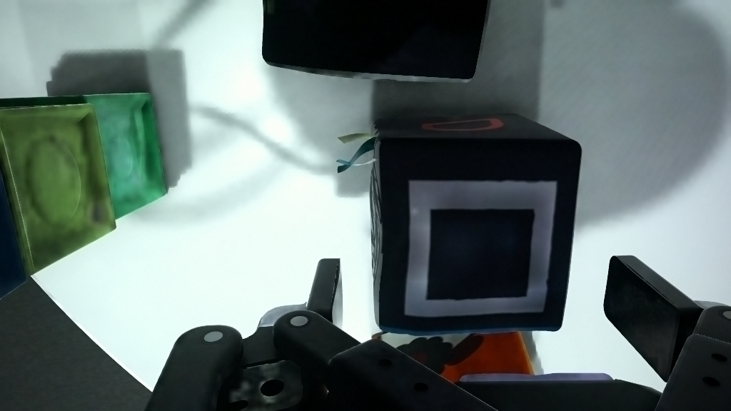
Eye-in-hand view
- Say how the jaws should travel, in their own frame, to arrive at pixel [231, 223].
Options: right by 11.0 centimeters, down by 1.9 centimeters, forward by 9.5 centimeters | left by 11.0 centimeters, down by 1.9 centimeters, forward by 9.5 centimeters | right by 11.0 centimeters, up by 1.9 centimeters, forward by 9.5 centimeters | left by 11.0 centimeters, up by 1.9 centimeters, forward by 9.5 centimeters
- left by 11.0 centimeters, down by 1.9 centimeters, forward by 9.5 centimeters
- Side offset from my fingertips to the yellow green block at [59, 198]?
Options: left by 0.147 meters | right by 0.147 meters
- left by 0.147 meters
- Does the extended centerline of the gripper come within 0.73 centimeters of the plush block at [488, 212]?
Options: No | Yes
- No
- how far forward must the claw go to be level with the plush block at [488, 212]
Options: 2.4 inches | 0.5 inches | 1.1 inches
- 0.5 inches
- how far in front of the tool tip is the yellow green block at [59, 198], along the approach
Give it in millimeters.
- 12 millimeters.
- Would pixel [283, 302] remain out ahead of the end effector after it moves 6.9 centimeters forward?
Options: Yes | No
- Yes
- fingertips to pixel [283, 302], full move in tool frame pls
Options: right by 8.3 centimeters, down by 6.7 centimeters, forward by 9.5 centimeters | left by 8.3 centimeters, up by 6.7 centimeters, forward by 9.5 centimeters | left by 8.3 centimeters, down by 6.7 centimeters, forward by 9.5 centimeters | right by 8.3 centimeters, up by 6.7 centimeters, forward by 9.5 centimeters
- left by 8.3 centimeters, down by 6.7 centimeters, forward by 9.5 centimeters
